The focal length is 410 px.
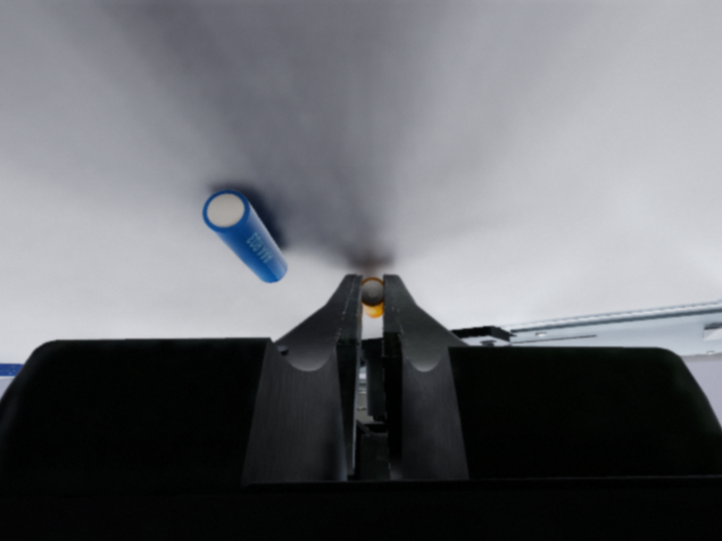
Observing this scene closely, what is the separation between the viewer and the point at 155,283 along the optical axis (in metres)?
0.171

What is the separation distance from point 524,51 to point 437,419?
50 mm

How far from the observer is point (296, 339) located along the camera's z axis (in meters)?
0.089

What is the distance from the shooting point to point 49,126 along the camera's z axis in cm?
7.3

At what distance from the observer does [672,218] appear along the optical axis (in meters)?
0.113

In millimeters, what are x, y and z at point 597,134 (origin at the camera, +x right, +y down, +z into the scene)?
(44, -25, 75)

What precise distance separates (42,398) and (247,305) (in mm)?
183

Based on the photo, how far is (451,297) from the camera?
20.4 cm

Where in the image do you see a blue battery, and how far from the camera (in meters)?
[248, 235], 0.097 meters

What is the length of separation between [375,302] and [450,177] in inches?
2.39

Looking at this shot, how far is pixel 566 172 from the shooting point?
88mm

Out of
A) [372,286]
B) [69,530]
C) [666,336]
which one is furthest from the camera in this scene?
[666,336]

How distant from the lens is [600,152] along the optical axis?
8.1 centimetres

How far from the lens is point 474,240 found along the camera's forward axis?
0.128 metres

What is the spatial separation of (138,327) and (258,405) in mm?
276

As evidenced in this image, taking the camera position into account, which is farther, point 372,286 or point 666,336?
point 666,336

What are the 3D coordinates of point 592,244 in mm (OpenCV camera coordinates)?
(77, -8, 133)

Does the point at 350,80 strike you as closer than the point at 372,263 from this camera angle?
Yes
